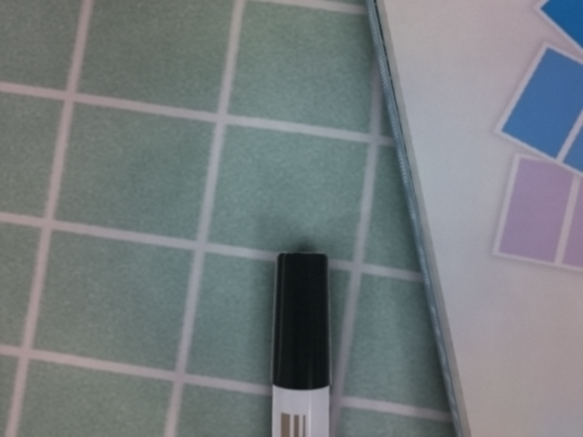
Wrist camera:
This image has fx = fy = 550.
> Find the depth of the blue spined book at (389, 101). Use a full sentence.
As far as I can tell, the blue spined book at (389, 101) is 16 cm from the camera.
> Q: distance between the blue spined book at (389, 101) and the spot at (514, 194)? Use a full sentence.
The spot at (514, 194) lies at a distance from the blue spined book at (389, 101) of about 4 cm.
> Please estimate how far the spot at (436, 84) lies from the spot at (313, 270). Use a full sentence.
The straight-line distance between the spot at (436, 84) and the spot at (313, 270) is 6 cm.
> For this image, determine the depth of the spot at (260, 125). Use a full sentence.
The spot at (260, 125) has a depth from the camera of 17 cm.
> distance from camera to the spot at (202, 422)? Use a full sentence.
The distance from the camera to the spot at (202, 422) is 16 cm.
